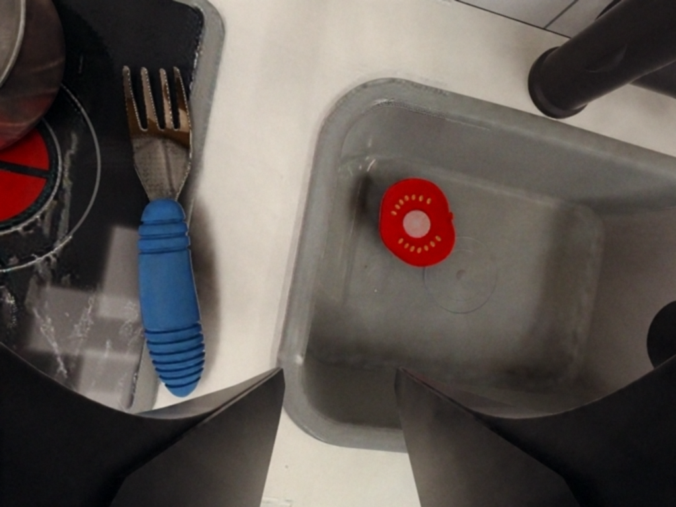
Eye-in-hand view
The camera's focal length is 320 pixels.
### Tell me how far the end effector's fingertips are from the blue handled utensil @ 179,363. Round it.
Approx. 0.07 m.

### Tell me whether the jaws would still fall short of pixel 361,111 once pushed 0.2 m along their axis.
Nope.

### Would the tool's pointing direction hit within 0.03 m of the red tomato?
Nope.

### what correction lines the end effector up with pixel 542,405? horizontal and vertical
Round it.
Right by 0.14 m and down by 0.10 m.

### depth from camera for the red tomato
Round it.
Approx. 0.20 m.

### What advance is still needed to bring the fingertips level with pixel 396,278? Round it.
Approx. 0.10 m.

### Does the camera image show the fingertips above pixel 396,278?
Nope.

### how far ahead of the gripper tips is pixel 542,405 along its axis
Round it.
Approx. 0.05 m.

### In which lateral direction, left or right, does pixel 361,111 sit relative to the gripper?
Right.

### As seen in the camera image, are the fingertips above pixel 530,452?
Yep.

